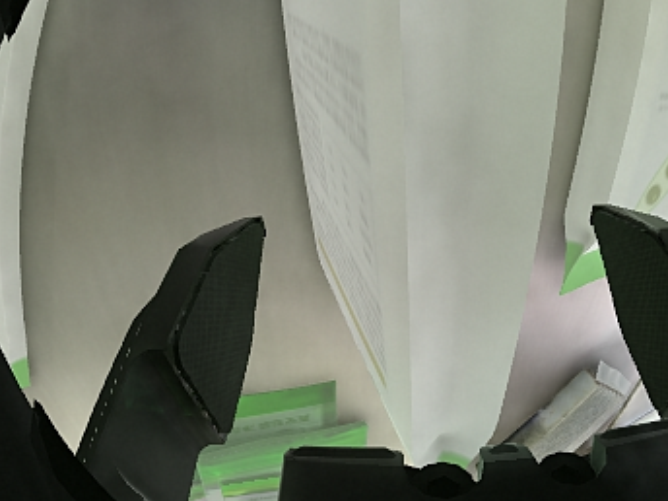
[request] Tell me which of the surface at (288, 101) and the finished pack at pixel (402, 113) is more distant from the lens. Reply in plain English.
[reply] Probably the surface at (288, 101).
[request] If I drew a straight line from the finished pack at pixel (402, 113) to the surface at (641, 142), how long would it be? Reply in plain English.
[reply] Estimated: 21.5 centimeters.
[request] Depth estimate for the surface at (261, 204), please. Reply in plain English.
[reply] Close to 21.2 centimeters.
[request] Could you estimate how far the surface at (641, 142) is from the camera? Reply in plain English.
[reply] It's about 20.9 centimeters away.
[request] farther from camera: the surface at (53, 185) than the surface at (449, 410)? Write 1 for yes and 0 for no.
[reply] 1
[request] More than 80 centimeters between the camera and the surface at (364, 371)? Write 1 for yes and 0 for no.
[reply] 0
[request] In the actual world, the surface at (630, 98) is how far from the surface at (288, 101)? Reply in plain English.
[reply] My estimate is 17.5 centimeters.
